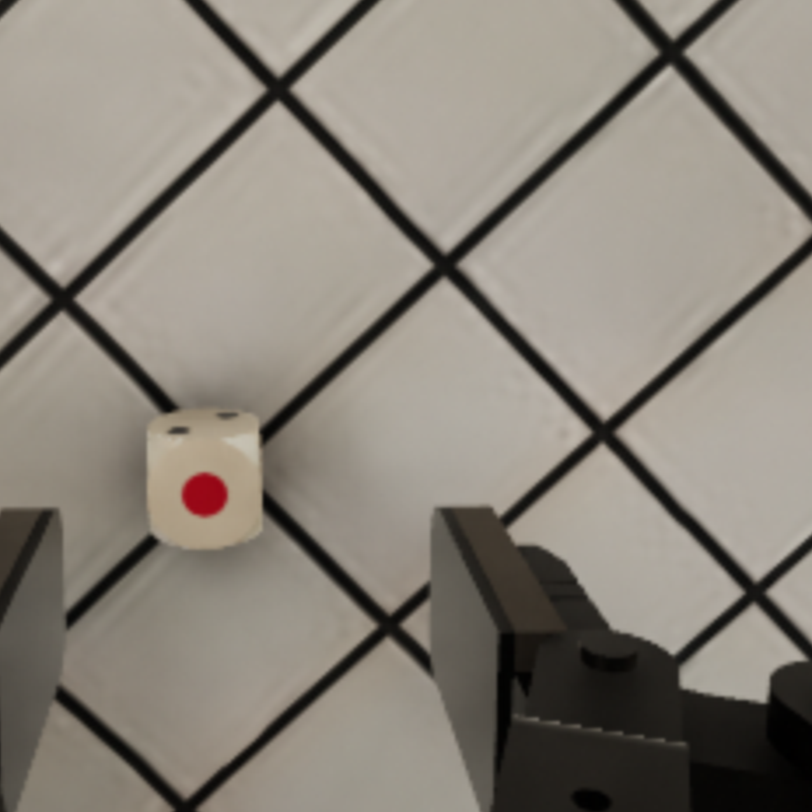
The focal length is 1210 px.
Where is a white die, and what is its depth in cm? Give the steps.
Location: (215, 449)
Opposite edges: (204, 409), (204, 548)
Size in the image = 548 - 409 = 139 px
Physical size ~ 2.1 cm
Depth = focal length * physical size / size in the image = 1210 * 2.1 / 139 = 18.3 cm
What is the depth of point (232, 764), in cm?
20.4
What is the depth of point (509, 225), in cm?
18.9
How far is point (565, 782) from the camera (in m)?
0.080
